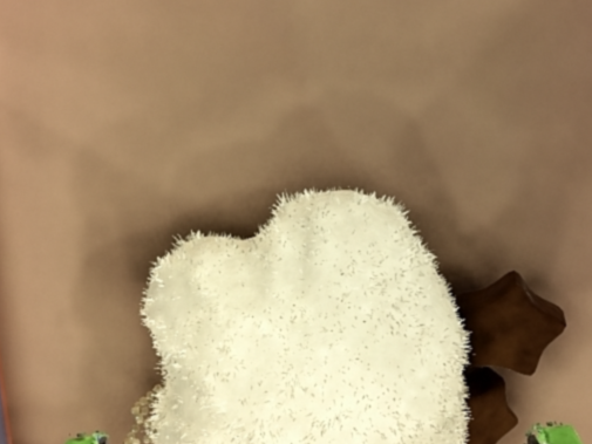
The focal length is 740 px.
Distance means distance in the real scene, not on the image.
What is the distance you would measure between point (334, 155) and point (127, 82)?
0.157 feet

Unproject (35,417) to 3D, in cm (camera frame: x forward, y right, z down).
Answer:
(19.6, -7.0, 5.2)

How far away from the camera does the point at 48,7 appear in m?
0.156

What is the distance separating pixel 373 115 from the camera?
6.31 inches

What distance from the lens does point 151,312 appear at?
0.155 meters

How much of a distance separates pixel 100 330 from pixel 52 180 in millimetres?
40

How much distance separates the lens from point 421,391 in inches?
5.76

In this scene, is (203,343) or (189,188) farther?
(189,188)

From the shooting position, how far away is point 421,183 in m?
0.166

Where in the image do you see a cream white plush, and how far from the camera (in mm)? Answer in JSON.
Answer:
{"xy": [254, 345], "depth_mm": 144}

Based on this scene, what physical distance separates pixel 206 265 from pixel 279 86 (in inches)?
1.65

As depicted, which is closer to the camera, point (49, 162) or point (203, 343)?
point (203, 343)

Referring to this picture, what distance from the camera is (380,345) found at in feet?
0.465

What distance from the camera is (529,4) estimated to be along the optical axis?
150 millimetres

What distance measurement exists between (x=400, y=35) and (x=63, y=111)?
0.075m

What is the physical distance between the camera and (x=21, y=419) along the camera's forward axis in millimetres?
196

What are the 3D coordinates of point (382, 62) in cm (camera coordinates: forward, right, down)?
(15.6, 1.8, -3.4)
